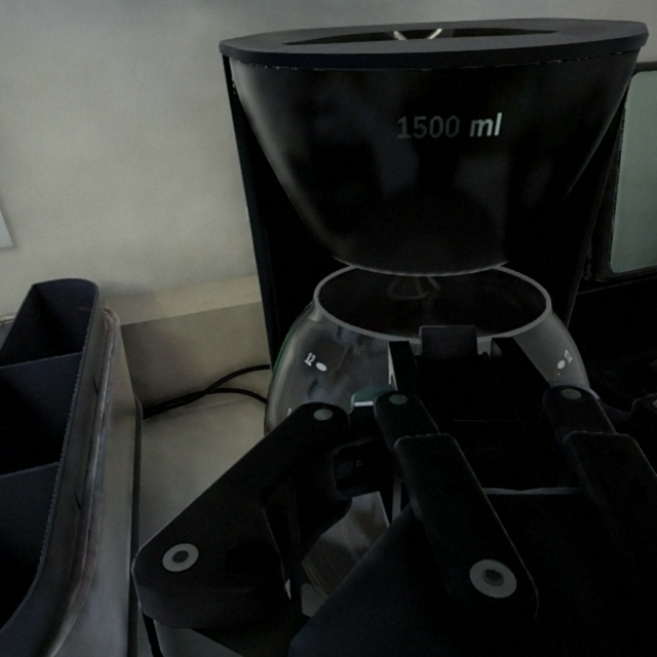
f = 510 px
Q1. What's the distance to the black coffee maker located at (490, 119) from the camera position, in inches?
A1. Depth: 6.7 inches.

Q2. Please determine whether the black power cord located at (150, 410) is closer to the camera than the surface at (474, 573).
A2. No.

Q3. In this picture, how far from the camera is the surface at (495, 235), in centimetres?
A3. 21.0 centimetres.

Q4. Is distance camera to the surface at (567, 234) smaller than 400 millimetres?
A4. Yes.

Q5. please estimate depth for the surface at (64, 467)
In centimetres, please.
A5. Roughly 21.2 centimetres from the viewpoint.

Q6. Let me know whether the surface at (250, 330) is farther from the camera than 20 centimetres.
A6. Yes.

